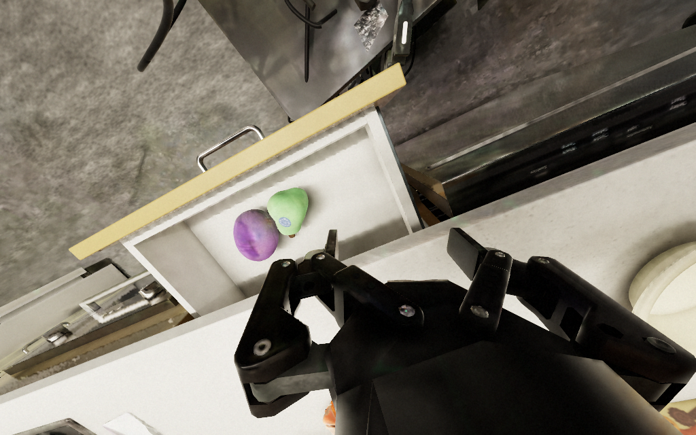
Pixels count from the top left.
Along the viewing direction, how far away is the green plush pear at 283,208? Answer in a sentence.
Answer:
From the lens, the green plush pear at 283,208 is about 29.9 cm away.
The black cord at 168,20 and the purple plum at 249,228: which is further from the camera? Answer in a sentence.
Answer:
Looking at the black cord at 168,20 and the purple plum at 249,228, the one further back is the purple plum.
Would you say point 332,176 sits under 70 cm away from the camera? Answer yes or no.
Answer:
Yes
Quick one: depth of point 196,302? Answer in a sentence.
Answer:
Looking through the camera, point 196,302 is about 34.7 cm away.
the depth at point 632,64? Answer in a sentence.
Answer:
Point 632,64 has a depth from the camera of 33.9 cm.
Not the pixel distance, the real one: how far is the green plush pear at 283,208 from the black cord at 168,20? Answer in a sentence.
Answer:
The real-world distance between the green plush pear at 283,208 and the black cord at 168,20 is approximately 20.7 cm.
